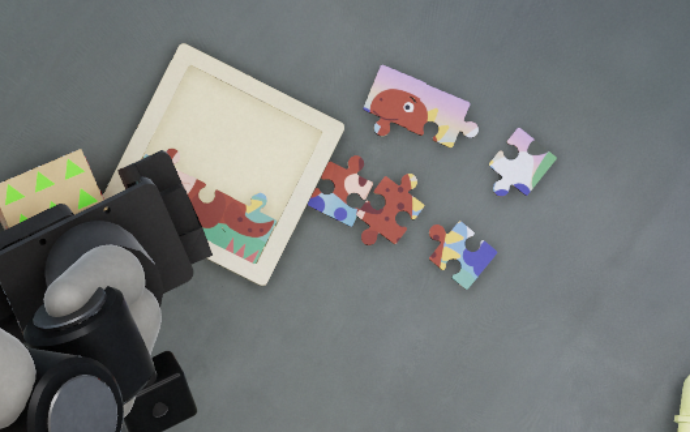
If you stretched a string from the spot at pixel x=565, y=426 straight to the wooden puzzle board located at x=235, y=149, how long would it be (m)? 0.26 meters
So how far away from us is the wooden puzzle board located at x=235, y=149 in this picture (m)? 2.32 meters
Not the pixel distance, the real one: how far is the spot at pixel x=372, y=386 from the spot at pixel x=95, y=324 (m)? 0.30 meters
